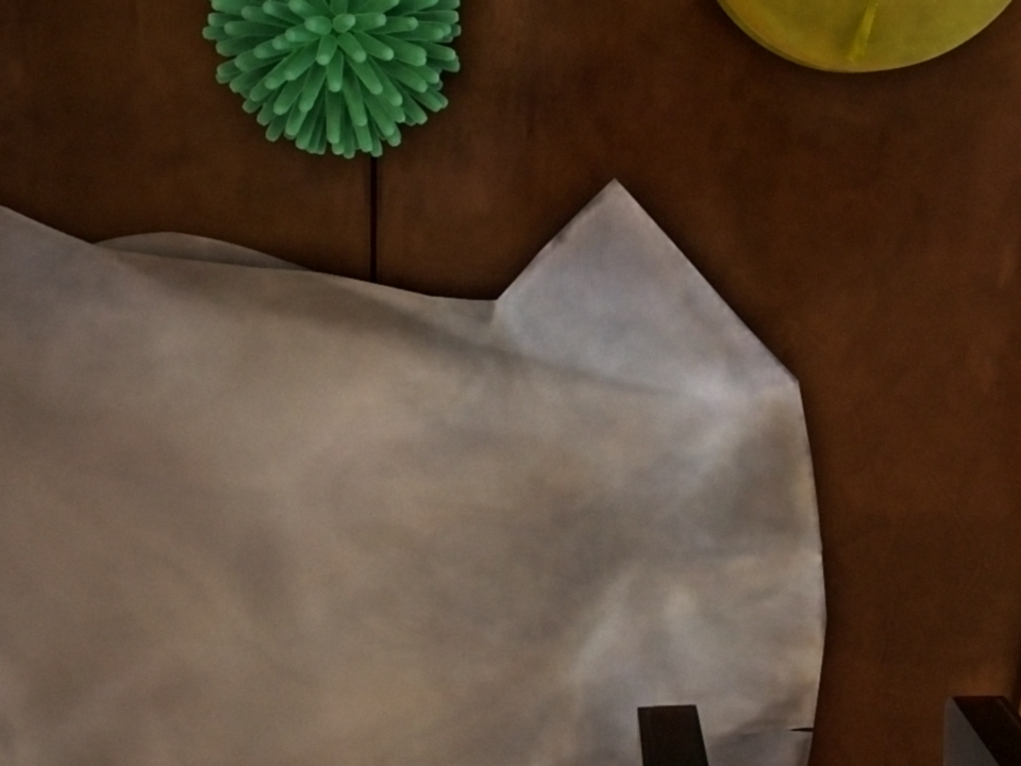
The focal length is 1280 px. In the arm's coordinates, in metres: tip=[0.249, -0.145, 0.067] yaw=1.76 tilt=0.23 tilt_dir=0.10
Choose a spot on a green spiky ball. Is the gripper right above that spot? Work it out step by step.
Green spiky ball: pixel (286, 52)
Spot straight below the gripper: (750, 472)
Gap right in the picture ≈ -0.076 m
Gap up in the picture ≈ 0.083 m
Picture right, in the arm's axes = (cos(yaw), sin(yaw)) = (cos(1.76), sin(1.76)) = (-0.188, 0.982)
Picture up, in the arm's axes = (-sin(yaw), cos(yaw)) = (-0.982, -0.188)
Move = gap right × picture right + gap up × picture up = -0.076 × (-0.188, 0.982) + 0.083 × (-0.982, -0.188) = (-0.067, -0.090) m
Target = tip + move = (0.249, -0.145) + (-0.067, -0.090) = (0.182, -0.235) m
Distance to move = √((-0.067)² + (-0.090)²) = 0.112 m
Lined up (within 0.02 m)? 0.112 ≥ 0.02, so no
